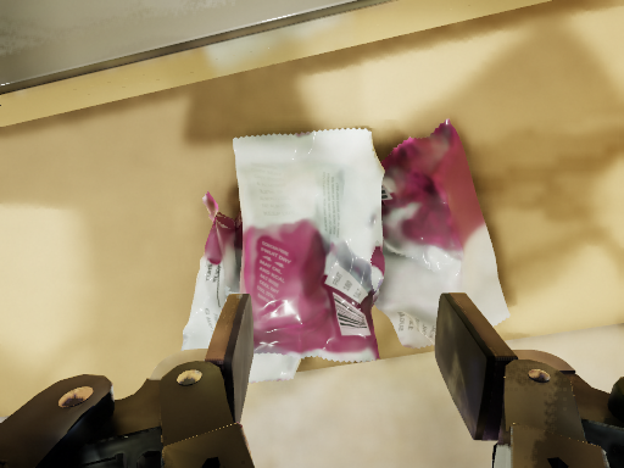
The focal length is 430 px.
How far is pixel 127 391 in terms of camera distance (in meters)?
0.267

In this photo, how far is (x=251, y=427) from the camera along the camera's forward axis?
8.68 inches

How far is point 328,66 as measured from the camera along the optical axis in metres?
0.204

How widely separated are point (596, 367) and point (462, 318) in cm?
14.7

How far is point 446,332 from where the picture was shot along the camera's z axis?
122mm

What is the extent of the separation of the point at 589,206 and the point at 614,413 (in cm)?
16.9

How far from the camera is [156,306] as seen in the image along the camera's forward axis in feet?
0.813

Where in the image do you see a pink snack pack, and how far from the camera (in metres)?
[336,211], 0.200 metres

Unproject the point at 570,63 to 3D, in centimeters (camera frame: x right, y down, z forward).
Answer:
(11.9, -7.8, 19.9)

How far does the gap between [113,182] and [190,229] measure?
1.81 inches

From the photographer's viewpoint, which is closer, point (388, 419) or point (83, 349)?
point (388, 419)

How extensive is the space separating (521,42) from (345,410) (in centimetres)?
19.4

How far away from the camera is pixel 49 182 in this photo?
0.228 m

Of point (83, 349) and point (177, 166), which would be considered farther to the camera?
point (83, 349)

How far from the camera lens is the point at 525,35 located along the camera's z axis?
196 millimetres

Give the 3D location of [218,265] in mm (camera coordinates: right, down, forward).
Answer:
(-44, 15, 205)

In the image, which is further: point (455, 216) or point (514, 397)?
point (455, 216)

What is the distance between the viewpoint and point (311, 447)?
199 millimetres
